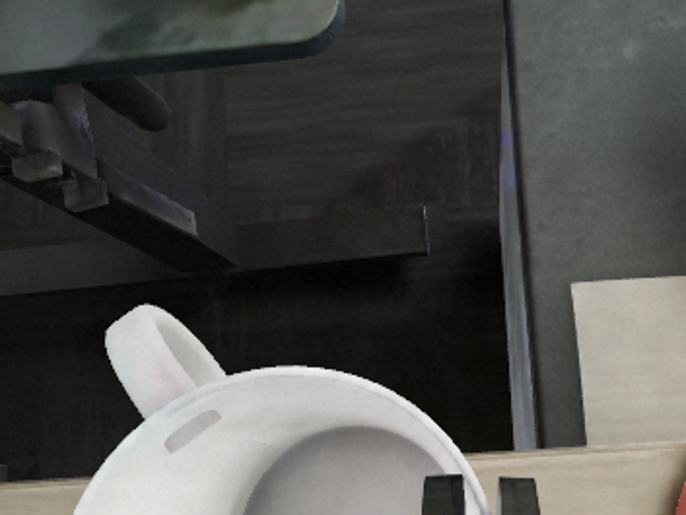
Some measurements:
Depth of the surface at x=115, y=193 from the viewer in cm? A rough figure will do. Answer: 45 centimetres
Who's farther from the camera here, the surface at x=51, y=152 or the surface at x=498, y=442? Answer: the surface at x=498, y=442
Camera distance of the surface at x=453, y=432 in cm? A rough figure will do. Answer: 98 centimetres
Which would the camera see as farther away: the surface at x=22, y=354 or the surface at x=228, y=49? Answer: the surface at x=22, y=354
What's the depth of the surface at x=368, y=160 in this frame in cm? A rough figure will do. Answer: 111 centimetres
